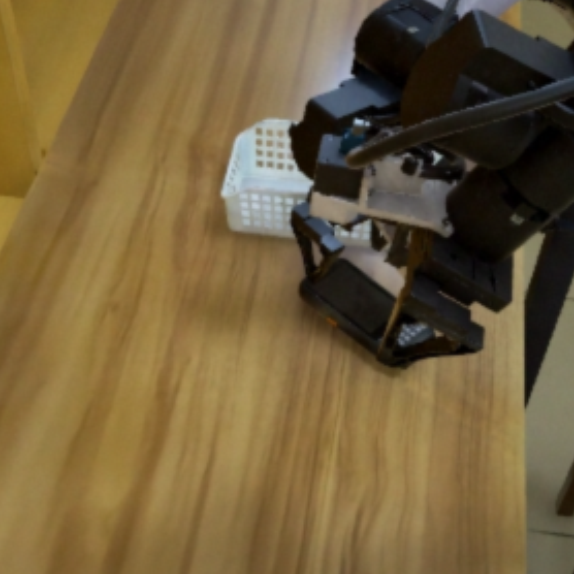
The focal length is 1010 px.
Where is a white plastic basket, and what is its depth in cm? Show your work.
Location: (267, 217)
Endpoints: (256, 232), (284, 119)
Size in the image = √((284 − 256)² + (232 − 119)²) = 116 px
True size ≈ 14.0 cm
Distance from the camera = focal length × true size / size in the image = 1010 × 14.0 / 116 = 121.9 cm
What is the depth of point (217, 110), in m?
1.332
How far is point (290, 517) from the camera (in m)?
0.949
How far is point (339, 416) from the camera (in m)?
1.028
